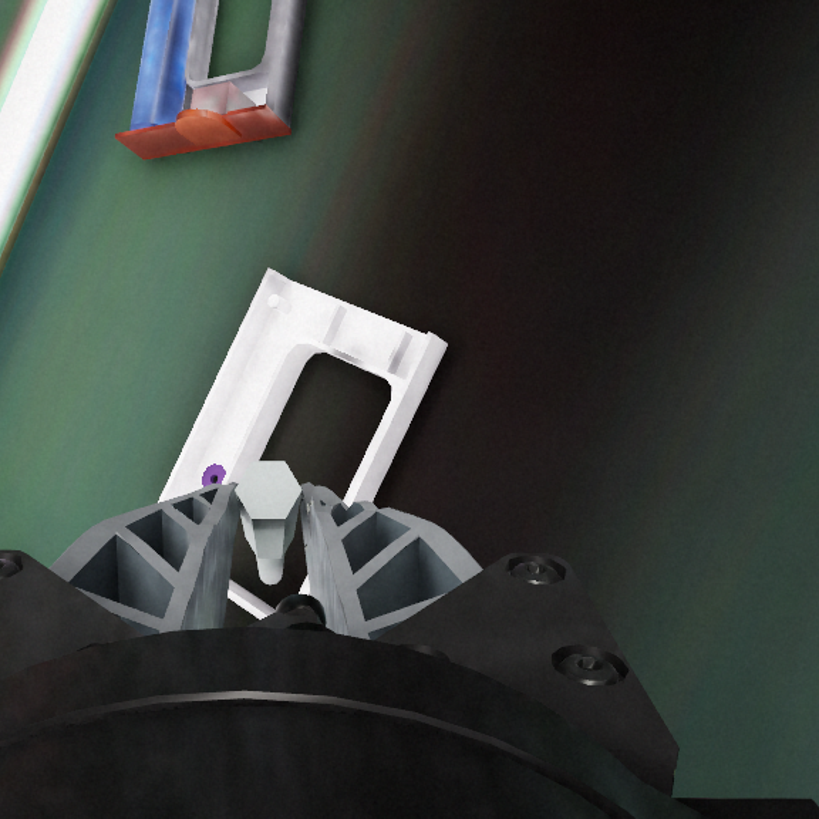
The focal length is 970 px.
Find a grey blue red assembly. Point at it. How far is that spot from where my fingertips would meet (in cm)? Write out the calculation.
Where the fingertips would meet: at (270, 495), depth ≈ 16.3 cm
Grey blue red assembly: at (201, 108), depth ≈ 32.9 cm
Forward = object depth - fingertip depth = 32.9 - 16.3 = 16.6 cm
Right of the fingertips ≈ -2.4 cm
Down from the fingertips ≈ -11.7 cm
Distance = √(forward² + right² + down²) = √(16.6² + (-2.4)² + (-11.7)²) = 20.5 cm
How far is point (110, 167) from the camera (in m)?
0.38
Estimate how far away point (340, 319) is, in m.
0.30
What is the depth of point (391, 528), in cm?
13.2
